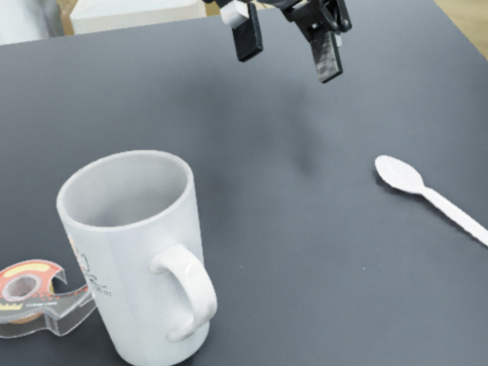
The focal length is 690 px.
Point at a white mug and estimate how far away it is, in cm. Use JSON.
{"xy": [145, 208], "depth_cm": 47.9}
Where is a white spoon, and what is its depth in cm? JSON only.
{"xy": [395, 178], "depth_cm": 61.2}
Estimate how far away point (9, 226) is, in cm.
62.5
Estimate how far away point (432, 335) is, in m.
0.463
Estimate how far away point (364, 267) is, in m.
0.525
